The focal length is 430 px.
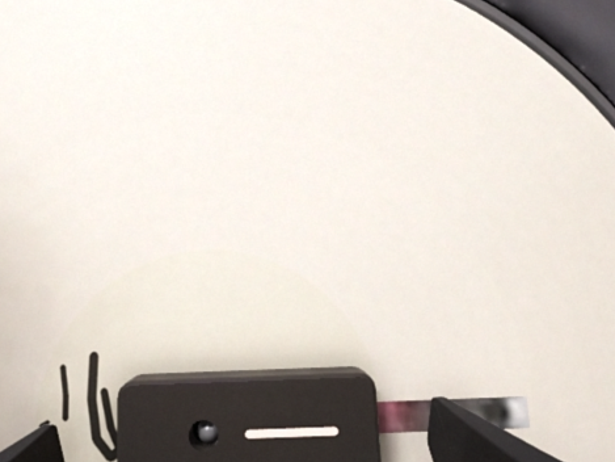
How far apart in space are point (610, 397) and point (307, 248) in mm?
95

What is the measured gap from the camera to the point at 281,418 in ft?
0.369

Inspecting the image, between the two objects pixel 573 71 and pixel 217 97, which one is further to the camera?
pixel 573 71

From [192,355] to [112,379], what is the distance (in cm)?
2.4

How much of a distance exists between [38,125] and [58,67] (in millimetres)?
20

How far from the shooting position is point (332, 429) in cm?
11.3

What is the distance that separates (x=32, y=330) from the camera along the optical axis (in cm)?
11.8

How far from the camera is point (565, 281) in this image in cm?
13.6

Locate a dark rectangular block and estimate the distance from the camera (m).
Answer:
(269,436), 0.111 m

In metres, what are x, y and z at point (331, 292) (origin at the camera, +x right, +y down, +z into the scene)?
(0.005, 0.018, 0.128)

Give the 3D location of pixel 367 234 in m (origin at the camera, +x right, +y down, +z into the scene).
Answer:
(0.016, 0.001, 0.132)

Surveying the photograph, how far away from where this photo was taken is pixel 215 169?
5.10 inches

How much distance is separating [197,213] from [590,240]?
0.117 m

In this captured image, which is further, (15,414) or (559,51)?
(559,51)

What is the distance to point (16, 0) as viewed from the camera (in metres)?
0.130

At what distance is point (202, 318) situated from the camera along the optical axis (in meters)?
0.123

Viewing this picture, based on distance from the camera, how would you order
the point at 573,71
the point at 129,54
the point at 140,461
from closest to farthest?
1. the point at 140,461
2. the point at 129,54
3. the point at 573,71

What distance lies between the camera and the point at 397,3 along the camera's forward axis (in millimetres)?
143
